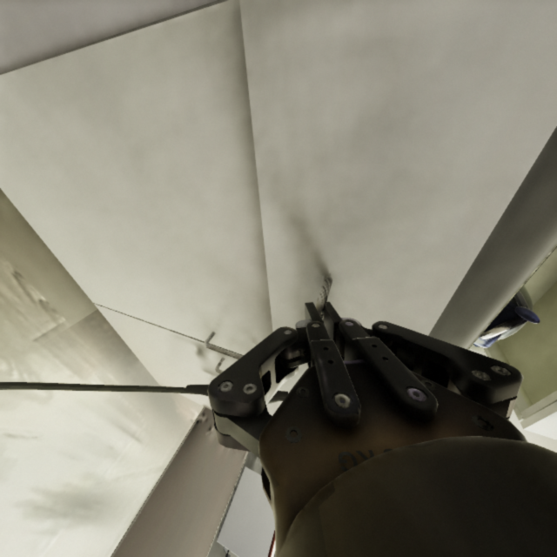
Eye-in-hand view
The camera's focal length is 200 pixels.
[INFO] nearer to lens (pixel (83, 406) / pixel (513, 371)): pixel (513, 371)
[INFO] pixel (521, 155) depth from viewpoint: 94 mm
[INFO] pixel (184, 115) camera distance: 174 mm
[INFO] pixel (193, 152) range from camera: 191 mm
[INFO] pixel (390, 107) z distance from camera: 101 mm
[INFO] pixel (466, 149) observed depth: 99 mm
[INFO] est. distance pixel (184, 115) to pixel (83, 406): 939 mm
